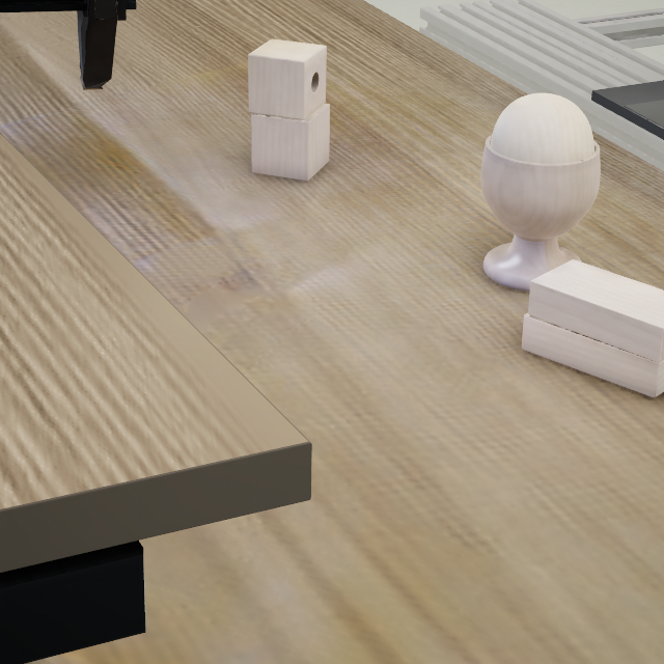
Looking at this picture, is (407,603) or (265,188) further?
(265,188)

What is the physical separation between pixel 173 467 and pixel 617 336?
343mm

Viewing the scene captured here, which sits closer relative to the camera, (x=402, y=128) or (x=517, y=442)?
(x=517, y=442)

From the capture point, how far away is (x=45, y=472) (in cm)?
34.4

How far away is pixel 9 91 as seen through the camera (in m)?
0.963

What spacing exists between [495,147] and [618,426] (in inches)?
5.73

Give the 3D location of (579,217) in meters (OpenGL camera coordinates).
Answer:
(0.103, 0.047, -0.732)

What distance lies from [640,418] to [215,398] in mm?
307

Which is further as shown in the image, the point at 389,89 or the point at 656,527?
the point at 389,89

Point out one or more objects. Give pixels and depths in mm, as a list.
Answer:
- plain wooden cube (280, 141): 846 mm
- wooden plank (580, 299): 665 mm
- wooden egg cup (565, 188): 718 mm
- white block (294, 68): 828 mm

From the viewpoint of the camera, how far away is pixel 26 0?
0.788 metres

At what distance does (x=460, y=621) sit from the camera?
0.531m

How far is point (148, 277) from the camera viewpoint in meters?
0.749

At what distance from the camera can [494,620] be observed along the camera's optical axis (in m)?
0.531

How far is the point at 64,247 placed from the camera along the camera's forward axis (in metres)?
0.441

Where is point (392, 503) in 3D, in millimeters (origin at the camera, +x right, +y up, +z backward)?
(20, -57, -590)

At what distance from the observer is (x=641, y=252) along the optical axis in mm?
783

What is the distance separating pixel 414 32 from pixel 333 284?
372mm
